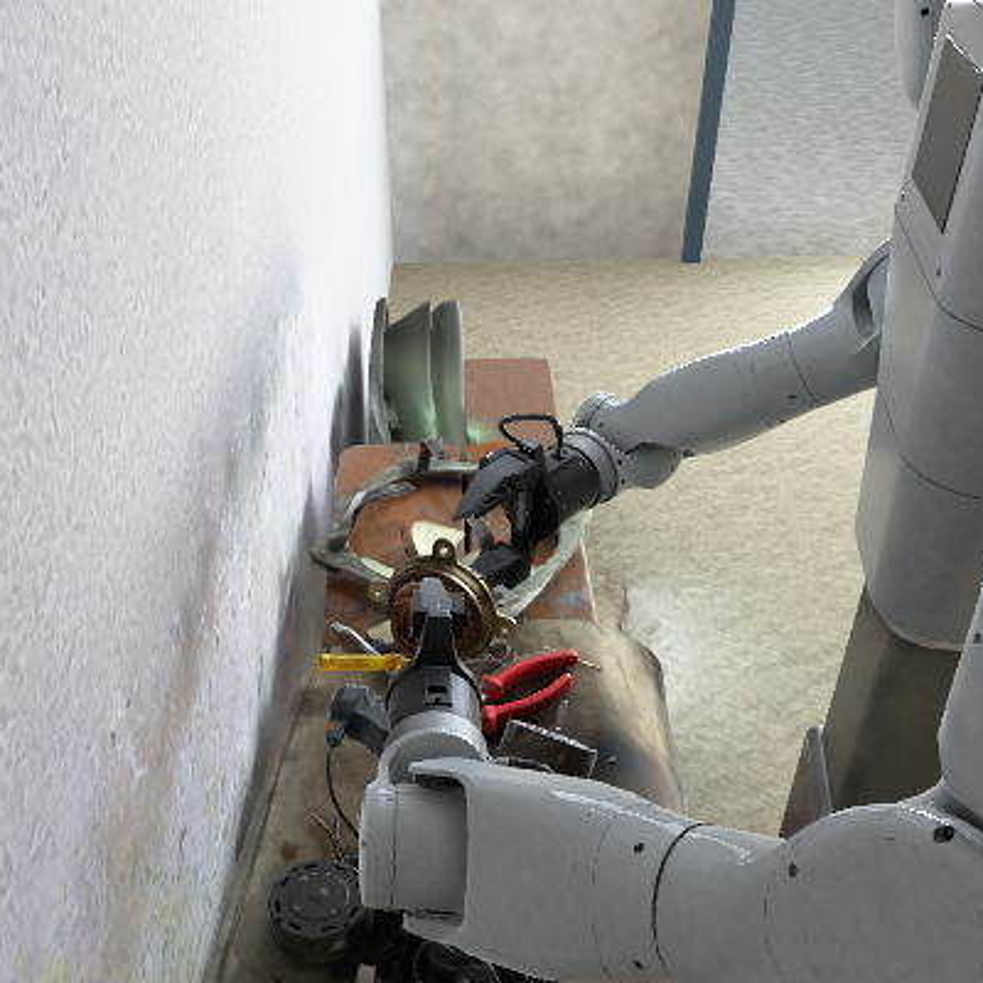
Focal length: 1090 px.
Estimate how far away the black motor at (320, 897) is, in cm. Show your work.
True size ≈ 9.1 cm
Opposite edges: (320, 860), (320, 962)
Size in the image = 962 - 860 = 102 px
Distance from the camera = focal length × true size / size in the image = 1090 × 9.1 / 102 = 97.2 cm
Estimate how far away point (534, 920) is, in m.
0.580
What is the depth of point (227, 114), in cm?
104.9
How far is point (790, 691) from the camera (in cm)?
180.2
